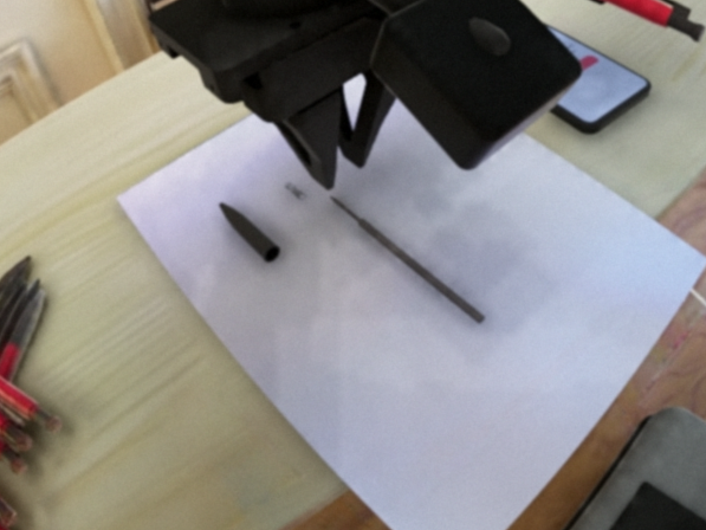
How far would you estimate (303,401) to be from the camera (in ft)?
0.798

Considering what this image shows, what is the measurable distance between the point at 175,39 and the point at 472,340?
0.571 ft

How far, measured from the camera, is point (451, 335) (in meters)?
0.251

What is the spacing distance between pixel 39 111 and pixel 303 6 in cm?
87.2

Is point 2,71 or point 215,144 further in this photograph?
point 2,71

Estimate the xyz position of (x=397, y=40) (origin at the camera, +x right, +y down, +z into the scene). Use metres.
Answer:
(0.010, -0.054, 0.128)

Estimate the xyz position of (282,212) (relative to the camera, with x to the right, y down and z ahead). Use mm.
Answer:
(-40, -29, 312)

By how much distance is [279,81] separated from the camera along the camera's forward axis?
0.557 ft

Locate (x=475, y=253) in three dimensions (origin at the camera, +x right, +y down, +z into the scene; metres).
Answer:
(0.061, -0.005, 0.275)

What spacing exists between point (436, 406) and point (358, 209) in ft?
0.391

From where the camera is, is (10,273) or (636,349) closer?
(636,349)

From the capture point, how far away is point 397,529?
20.4 centimetres

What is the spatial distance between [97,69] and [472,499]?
35.94 inches

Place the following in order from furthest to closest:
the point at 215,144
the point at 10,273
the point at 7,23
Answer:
the point at 7,23, the point at 215,144, the point at 10,273

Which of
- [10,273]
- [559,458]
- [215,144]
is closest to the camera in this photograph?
[559,458]

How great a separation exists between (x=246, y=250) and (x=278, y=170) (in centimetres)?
5.9

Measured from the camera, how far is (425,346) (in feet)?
0.820

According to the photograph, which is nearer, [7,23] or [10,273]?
[10,273]

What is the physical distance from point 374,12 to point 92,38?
79.9 cm

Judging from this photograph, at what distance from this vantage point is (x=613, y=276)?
0.253 meters

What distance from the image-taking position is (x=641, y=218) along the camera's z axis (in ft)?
0.882

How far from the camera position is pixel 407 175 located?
313 mm

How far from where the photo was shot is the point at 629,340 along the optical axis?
0.232 m
